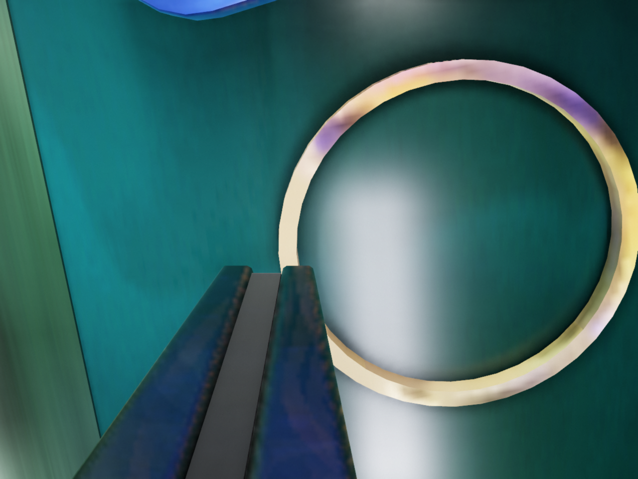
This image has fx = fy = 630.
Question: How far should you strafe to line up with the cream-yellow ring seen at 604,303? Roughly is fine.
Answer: For the cream-yellow ring seen at 604,303: 3 in to the right.

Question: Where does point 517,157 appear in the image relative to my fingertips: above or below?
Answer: In the image, point 517,157 is above the fingertips.

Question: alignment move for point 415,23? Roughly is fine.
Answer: Translate 1 in to the right and 2 in up.

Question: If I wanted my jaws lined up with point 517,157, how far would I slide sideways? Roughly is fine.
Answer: 2 in to the right.

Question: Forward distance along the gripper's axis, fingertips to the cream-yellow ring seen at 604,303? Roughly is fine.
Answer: About 2 in, forward only.

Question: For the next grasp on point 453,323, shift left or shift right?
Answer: Right, as far as I can tell.

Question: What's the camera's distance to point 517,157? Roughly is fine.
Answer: I'd say 6 in.

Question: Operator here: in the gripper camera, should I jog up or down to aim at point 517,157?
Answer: The answer is up.

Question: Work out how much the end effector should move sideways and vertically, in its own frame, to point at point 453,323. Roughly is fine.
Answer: The sideways and vertical offset from the gripper's axis to point 453,323 is 2 in to the right and 1 in down.

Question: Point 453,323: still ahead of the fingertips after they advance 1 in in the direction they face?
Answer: yes

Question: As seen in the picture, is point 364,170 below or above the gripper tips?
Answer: Point 364,170 appears above the gripper tips in the picture.

